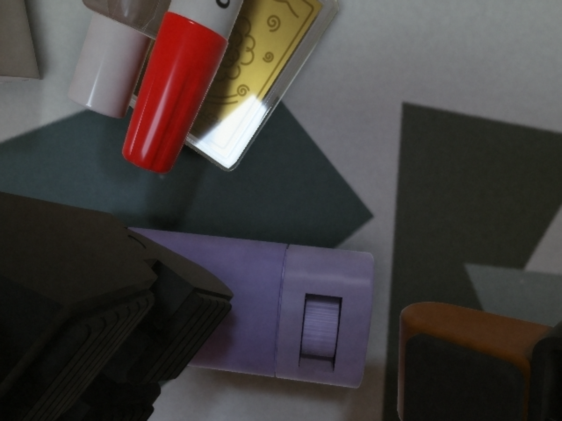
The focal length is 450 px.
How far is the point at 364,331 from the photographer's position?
11.9 cm

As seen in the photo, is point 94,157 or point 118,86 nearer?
point 118,86

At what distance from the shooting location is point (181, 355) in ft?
0.308

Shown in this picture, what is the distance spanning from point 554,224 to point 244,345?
9.6cm

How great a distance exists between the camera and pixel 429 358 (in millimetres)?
85

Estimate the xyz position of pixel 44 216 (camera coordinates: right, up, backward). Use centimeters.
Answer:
(-3.0, -0.1, -5.7)

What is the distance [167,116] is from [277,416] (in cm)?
10.9

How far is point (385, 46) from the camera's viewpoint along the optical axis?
0.125 meters

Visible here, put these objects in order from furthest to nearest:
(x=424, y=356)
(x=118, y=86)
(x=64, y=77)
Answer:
(x=64, y=77)
(x=118, y=86)
(x=424, y=356)

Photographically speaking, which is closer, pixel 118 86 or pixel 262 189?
pixel 118 86

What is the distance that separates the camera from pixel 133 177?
142 mm

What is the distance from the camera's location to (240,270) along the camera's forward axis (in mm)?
122

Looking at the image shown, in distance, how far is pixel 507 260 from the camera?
0.136 meters

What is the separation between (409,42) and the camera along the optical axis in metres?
0.124

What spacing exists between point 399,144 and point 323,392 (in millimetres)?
86

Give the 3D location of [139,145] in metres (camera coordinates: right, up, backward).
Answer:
(-0.035, 0.016, -0.113)

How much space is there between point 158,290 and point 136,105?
0.052 meters

